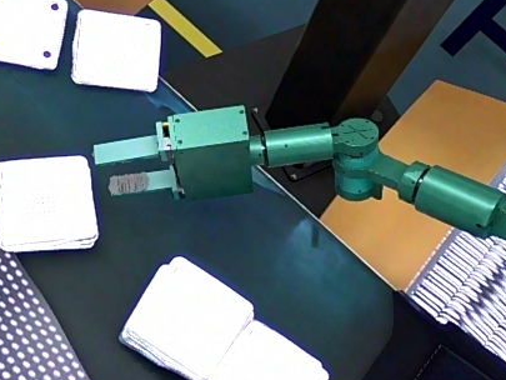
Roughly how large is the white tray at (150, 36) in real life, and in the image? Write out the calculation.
Real size ≈ 12.0 cm
Edges: (72, 45), (158, 55)
Apparent size = √((158 − 72)² + (55 − 45)²) = 87 px
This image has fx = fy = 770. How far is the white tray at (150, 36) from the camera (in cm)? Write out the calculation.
Depth = focal length × real size / apparent size = 770 × 12.0 / 87 = 106.2 cm
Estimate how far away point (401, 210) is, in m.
1.352
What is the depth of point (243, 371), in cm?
92.4
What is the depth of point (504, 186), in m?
1.437
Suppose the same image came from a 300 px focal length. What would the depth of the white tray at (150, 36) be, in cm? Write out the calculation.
Depth = focal length × real size / apparent size = 300 × 12.0 / 87 = 41.4 cm
